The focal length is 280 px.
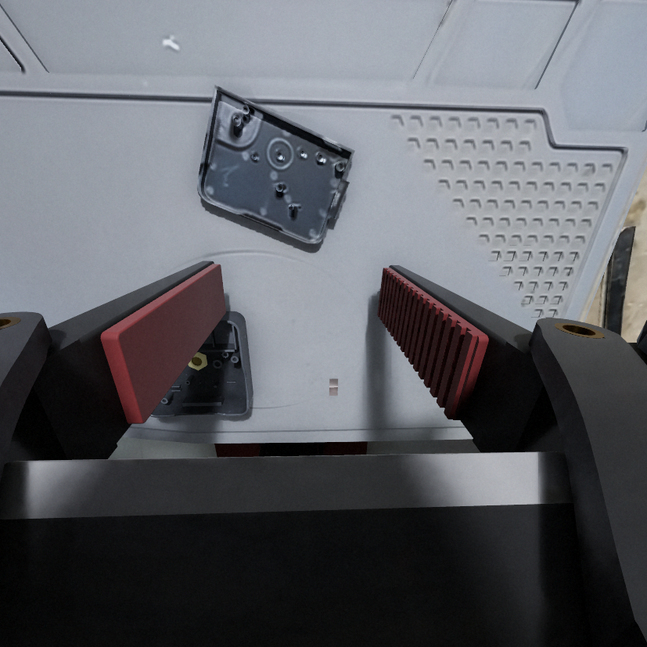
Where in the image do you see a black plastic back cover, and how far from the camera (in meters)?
(272, 149), 0.119 meters

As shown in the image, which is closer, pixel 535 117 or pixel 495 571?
pixel 495 571

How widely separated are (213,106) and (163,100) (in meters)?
0.022

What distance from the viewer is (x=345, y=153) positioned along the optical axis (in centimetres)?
12.1

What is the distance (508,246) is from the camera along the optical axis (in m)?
0.141

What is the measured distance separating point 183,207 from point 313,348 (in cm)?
9.3

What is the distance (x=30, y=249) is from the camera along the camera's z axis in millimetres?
130

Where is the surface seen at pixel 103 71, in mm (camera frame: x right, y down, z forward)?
(-83, -95, 109)

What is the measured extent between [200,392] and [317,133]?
0.463ft

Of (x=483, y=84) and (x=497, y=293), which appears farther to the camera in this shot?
(x=497, y=293)

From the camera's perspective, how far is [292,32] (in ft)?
0.354

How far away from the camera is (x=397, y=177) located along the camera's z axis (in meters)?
0.127

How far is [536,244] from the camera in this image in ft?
0.465

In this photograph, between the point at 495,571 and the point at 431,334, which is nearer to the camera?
the point at 495,571

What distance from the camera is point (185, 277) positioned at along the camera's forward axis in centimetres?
8.7

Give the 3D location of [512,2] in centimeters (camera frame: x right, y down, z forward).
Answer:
(6.9, -11.7, 10.9)

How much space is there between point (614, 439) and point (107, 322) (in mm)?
71

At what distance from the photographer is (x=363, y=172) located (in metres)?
0.126
